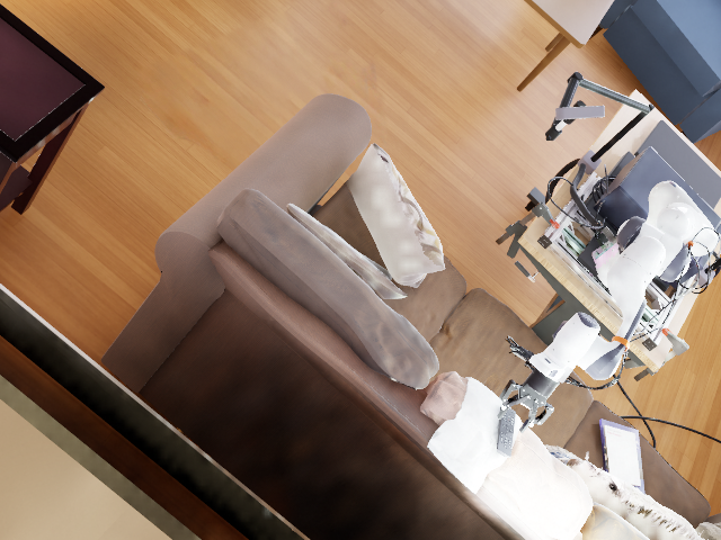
Query: Could you work out the distance between the white cloth at (x=477, y=434) and the purple book at (x=640, y=470) in feet?
Result: 3.4 ft
Query: Would the purple book at (x=640, y=470) be farther from the viewpoint than the white cloth at (x=477, y=434)?
Result: Yes
Query: Need to know the nearer one: the spot at pixel (x=50, y=55) or the spot at pixel (x=135, y=226).
Result: The spot at pixel (x=50, y=55)
Query: how far is it the spot at pixel (x=136, y=330) to the spot at pixel (x=49, y=316)
I need it in feet.
Result: 1.2 ft
Query: The spot at pixel (x=35, y=57) closer than 20 ft to the lens?
Result: Yes
